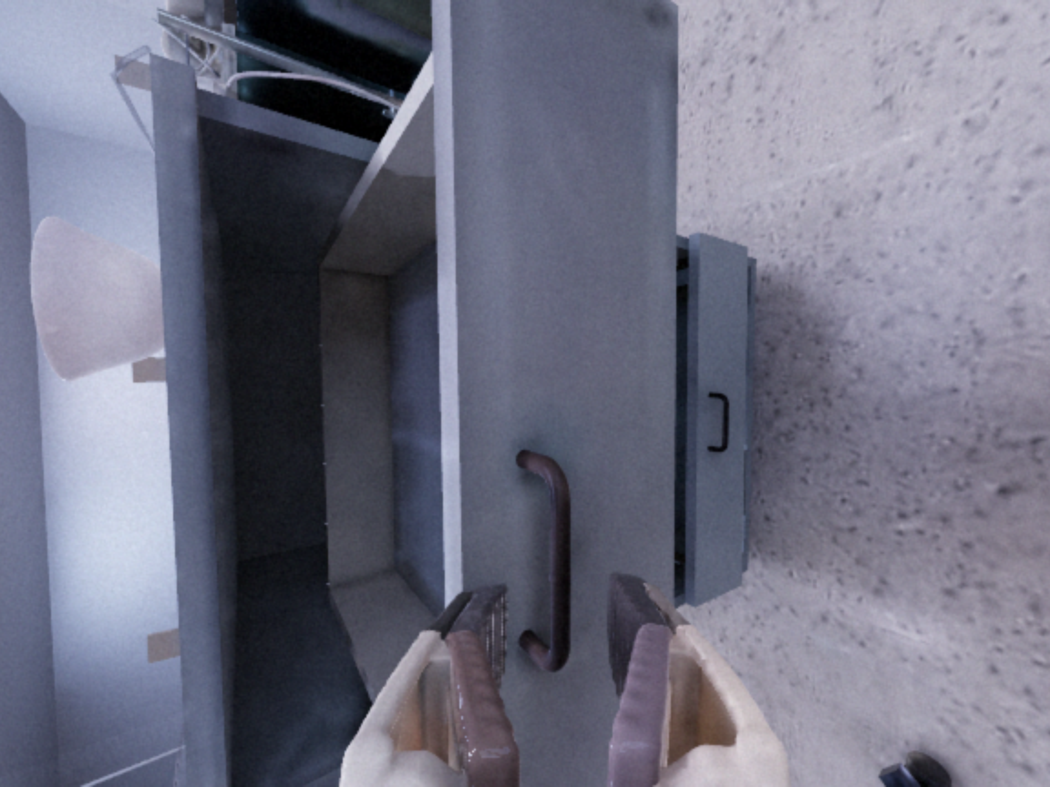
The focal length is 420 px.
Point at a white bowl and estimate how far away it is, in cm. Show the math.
Position in the image: (93, 301)
Opposite edges: (93, 235), (100, 371)
Size in the image = √((100 − 93)² + (371 − 235)²) = 136 px
Actual size ≈ 10.4 cm
Distance from the camera = focal length × actual size ÷ size in the image = 420 × 10.4 ÷ 136 = 32.1 cm
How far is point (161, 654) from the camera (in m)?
0.821
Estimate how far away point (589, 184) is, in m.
0.205
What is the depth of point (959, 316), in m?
0.591
